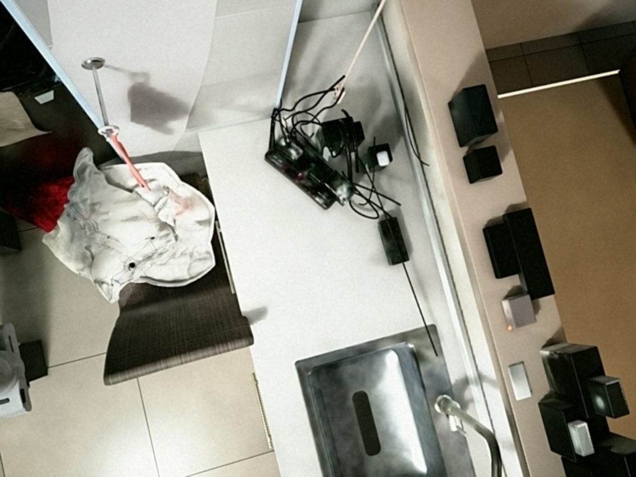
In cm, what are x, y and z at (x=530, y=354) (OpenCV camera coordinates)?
(51.3, 28.0, 142.4)

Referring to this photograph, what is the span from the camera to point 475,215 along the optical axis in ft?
4.738

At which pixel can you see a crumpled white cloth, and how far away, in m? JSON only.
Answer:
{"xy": [120, 234], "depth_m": 1.702}

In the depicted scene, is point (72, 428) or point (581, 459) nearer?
point (581, 459)

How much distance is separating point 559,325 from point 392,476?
71.5 centimetres

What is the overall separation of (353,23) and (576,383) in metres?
1.156

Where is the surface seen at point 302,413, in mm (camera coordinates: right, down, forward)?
(-43, 475, 1598)

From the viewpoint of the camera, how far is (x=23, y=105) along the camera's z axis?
1630 millimetres

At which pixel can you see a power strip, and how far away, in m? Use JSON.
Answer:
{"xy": [334, 186], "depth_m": 1.605}

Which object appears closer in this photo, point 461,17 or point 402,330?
point 461,17

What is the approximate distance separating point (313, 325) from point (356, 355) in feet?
0.483

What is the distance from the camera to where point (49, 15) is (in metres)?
0.889

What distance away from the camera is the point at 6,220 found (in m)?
2.240

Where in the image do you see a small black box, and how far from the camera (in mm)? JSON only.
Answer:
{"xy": [486, 166], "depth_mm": 1387}

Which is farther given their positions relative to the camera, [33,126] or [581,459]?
[33,126]

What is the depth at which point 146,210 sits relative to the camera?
1.737m

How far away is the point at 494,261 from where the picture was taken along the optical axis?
1.414 meters

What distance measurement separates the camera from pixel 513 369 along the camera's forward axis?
1.406 metres

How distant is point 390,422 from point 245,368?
2.582 ft

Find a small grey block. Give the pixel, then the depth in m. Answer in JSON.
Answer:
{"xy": [517, 305], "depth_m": 1.397}

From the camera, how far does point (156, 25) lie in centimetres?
99.7
